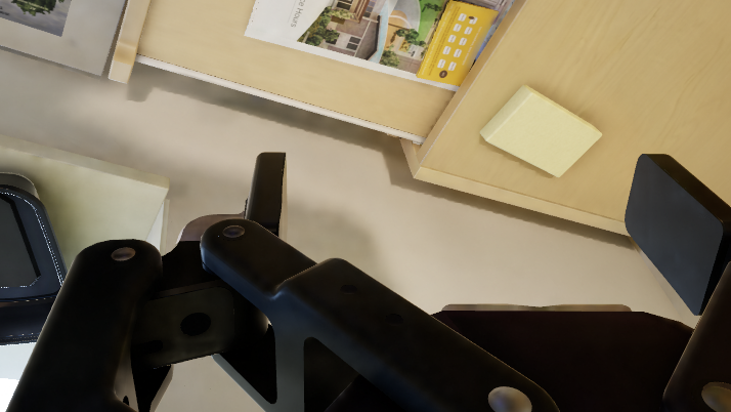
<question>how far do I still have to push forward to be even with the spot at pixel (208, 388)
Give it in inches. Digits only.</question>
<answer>9</answer>
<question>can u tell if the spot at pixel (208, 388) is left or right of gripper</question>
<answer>left</answer>
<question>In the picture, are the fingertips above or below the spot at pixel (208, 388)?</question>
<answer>above</answer>
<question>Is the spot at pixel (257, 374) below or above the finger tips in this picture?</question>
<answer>below</answer>
